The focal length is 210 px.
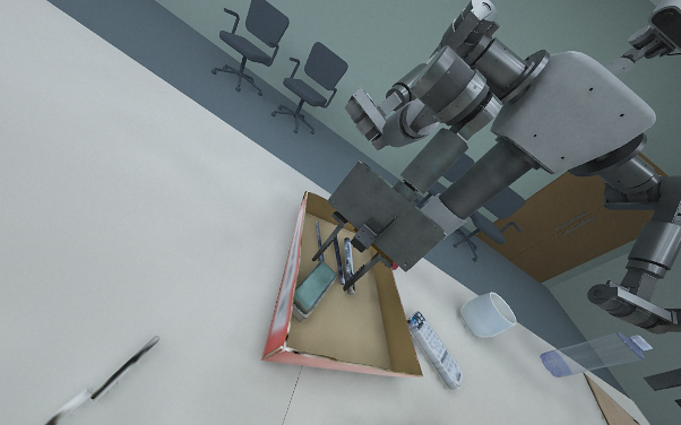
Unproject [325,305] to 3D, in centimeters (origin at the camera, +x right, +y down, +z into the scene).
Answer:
(-2.6, 17.5, 39.7)

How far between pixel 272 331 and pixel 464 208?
78.3cm

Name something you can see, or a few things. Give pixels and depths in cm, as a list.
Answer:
- green eraser [308,293]: 35.9 cm
- white remote control [441,357]: 43.5 cm
- clear water bottle [582,357]: 61.1 cm
- white mug [497,319]: 53.2 cm

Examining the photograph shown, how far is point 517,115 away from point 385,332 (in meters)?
0.72

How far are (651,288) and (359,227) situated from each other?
0.89 metres

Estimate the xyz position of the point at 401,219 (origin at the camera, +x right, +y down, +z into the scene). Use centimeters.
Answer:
(9.1, 1.2, 31.2)

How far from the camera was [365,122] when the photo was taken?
536 millimetres

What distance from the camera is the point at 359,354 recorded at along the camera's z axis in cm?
36.9

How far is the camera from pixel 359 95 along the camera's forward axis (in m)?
0.51

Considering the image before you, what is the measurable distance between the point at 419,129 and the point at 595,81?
0.57m

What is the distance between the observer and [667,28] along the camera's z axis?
49.6 cm

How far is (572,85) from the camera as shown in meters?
0.55

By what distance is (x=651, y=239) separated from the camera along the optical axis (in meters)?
0.61

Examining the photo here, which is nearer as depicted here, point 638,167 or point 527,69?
point 527,69

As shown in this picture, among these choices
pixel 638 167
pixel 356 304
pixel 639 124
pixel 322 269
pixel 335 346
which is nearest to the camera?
pixel 335 346

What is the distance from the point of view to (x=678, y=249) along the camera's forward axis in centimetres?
58.7

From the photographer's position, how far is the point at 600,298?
61.9 centimetres

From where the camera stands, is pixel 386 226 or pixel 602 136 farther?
pixel 602 136
